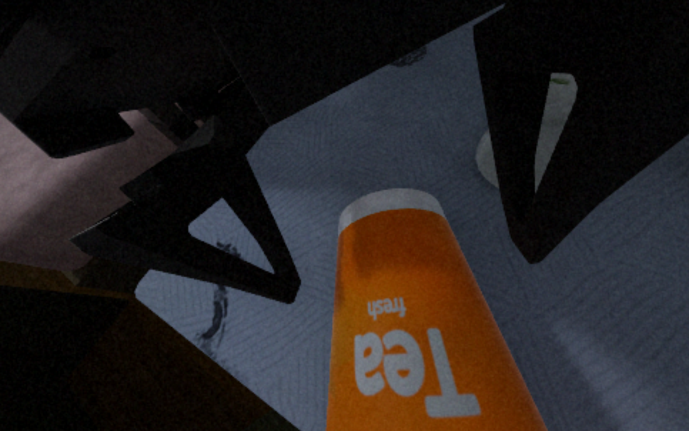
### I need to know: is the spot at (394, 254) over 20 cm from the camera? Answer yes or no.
No.

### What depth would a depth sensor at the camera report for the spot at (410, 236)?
Roughly 9.1 cm.

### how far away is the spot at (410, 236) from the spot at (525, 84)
Roughly 6.0 cm.

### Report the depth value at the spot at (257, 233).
Depth: 10.9 cm.

